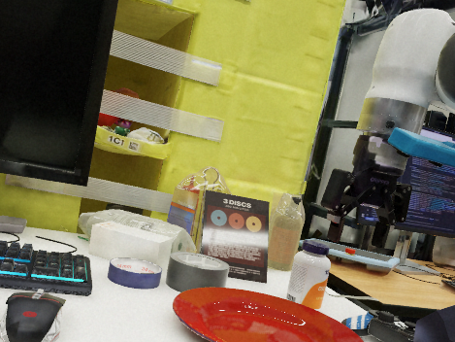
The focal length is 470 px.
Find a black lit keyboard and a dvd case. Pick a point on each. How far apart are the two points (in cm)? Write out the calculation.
Black lit keyboard: at (9, 270), depth ≈ 62.9 cm
Dvd case: at (233, 226), depth ≈ 93.9 cm
Difference in the image plane ≈ 32.7 cm
Depth difference = 93.9 - 62.9 = 31.0 cm
Distance = √(difference in the image plane² + depth difference²) = √(32.7² + 31.0²) = 45.1 cm
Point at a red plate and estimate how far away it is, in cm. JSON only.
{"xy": [282, 333], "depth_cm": 65.1}
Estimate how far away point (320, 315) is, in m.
0.712
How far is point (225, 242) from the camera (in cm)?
92.3
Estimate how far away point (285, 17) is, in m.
1.102
